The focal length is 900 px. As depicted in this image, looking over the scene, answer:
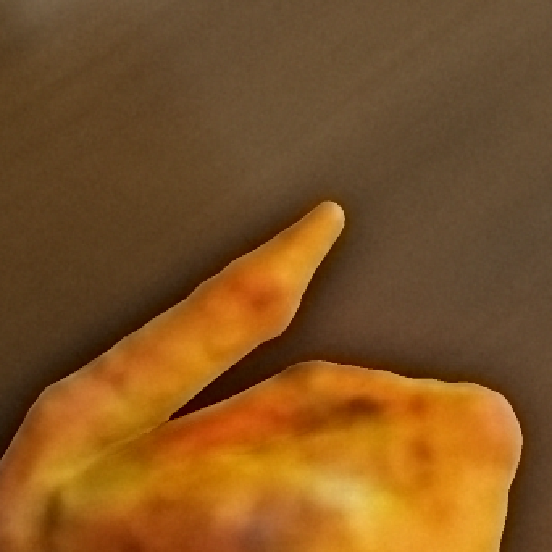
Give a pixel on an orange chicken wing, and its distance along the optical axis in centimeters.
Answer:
(305, 496), 8.4 centimeters

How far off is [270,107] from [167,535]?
0.051 m

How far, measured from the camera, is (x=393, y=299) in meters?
0.103

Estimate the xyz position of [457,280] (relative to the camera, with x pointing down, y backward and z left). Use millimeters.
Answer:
(0, -103, -21)

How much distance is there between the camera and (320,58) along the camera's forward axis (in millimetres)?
109

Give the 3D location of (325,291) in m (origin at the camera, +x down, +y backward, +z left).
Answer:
(0.002, -0.104, -0.006)

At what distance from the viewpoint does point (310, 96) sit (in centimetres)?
10.8

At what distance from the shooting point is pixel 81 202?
0.352 ft

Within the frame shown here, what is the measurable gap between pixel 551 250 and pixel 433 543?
3.9 cm

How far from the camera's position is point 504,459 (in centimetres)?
8.8

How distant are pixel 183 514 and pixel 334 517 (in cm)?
1.5

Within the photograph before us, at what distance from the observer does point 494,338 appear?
10.2cm

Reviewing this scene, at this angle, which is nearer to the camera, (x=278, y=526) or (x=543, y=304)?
(x=278, y=526)

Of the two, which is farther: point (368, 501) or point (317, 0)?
point (317, 0)

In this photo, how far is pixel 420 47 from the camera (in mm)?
108

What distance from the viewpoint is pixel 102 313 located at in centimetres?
10.5
